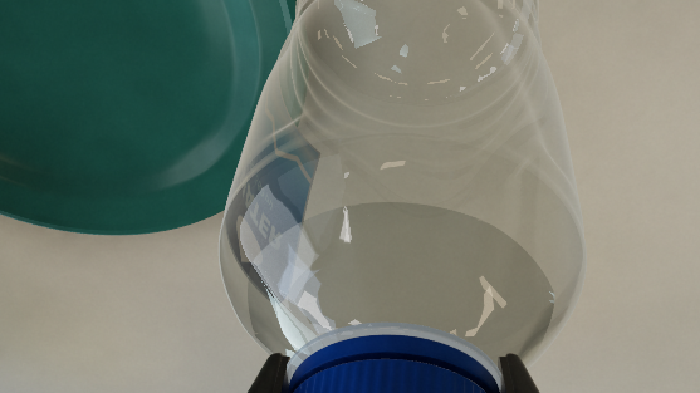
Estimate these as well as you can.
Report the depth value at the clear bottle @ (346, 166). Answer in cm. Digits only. 10.6
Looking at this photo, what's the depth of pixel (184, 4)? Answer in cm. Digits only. 24.4
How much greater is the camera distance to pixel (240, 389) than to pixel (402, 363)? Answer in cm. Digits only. 29.5
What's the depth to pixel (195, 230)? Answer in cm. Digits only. 31.8
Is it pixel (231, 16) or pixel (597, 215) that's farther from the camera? pixel (597, 215)
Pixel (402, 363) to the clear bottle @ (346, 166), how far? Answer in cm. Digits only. 2.8
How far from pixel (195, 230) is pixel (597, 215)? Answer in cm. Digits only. 16.0
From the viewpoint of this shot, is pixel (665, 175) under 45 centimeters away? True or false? true
